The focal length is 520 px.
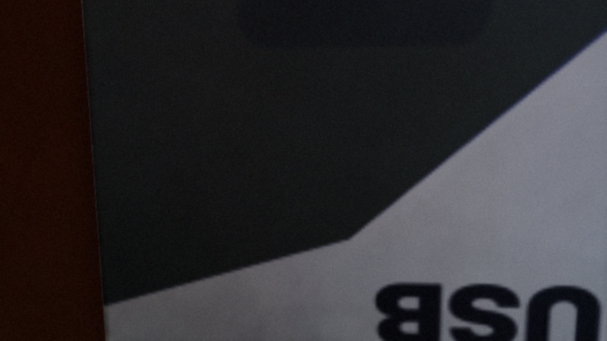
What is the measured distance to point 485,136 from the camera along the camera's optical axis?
72 millimetres

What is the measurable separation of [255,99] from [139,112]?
17mm

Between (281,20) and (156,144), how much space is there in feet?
0.084

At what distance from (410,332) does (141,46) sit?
2.27 inches

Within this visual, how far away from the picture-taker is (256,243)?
0.077 meters

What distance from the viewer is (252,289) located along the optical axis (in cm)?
7.8

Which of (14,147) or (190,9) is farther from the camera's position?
(14,147)

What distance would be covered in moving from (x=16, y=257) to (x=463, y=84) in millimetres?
107

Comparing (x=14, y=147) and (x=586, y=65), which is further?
(x=14, y=147)

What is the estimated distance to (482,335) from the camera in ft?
0.250

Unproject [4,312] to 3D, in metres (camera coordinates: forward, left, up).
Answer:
(0.124, 0.071, -0.034)

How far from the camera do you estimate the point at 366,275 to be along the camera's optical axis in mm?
76

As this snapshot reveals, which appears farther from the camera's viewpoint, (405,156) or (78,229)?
(78,229)

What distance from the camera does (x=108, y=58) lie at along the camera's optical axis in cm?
7.5

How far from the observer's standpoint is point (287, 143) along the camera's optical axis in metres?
0.075

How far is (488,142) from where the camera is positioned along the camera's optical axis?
72mm

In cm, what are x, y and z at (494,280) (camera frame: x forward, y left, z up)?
(7.5, -2.8, -1.6)

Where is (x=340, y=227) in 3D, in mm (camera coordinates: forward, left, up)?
(76, -5, -8)

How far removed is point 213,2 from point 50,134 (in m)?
0.064

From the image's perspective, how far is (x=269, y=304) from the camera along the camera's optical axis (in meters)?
0.078
